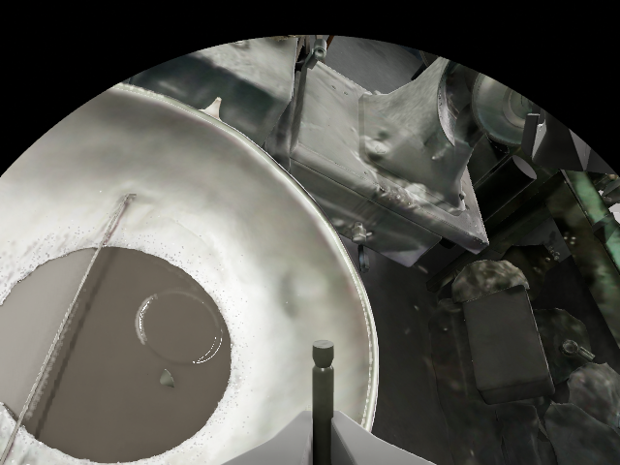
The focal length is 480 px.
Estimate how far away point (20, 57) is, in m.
0.02
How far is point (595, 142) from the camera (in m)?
0.01
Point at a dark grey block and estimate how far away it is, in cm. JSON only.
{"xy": [516, 341], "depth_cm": 159.5}
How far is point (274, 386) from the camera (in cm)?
34.2
